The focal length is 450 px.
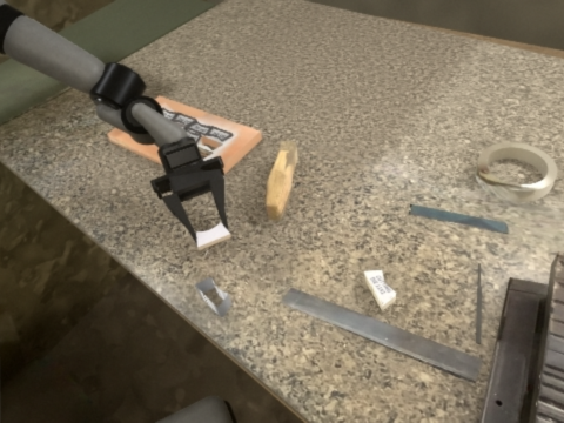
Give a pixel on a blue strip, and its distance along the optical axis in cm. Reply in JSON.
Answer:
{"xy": [472, 220], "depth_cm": 62.3}

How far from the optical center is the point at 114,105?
0.630 metres

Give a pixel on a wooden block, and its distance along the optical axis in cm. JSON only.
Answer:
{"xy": [279, 194], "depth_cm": 65.3}

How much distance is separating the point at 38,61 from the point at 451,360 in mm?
643

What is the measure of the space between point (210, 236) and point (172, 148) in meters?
0.136

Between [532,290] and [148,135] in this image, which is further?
[148,135]

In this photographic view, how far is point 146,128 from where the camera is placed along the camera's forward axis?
0.620 meters

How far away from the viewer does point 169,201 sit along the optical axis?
0.601 meters

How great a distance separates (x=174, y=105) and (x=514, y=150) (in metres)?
0.611

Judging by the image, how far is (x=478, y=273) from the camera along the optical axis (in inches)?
22.24

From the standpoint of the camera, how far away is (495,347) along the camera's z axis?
1.627 feet

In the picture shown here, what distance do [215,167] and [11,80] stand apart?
742 millimetres

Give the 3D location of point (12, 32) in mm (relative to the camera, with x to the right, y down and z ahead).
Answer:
(-354, -235, 587)

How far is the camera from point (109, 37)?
1.172 m

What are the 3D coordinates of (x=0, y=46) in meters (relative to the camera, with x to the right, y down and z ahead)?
(-0.375, -0.220, 0.595)

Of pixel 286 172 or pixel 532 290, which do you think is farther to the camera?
pixel 286 172

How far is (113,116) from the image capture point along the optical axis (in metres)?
0.634

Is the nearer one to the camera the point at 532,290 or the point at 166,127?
the point at 532,290

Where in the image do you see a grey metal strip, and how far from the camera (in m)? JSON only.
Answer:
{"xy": [390, 334], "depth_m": 0.524}

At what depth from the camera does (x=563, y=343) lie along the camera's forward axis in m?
0.428

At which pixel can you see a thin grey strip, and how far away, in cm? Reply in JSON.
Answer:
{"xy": [478, 306], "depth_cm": 53.5}
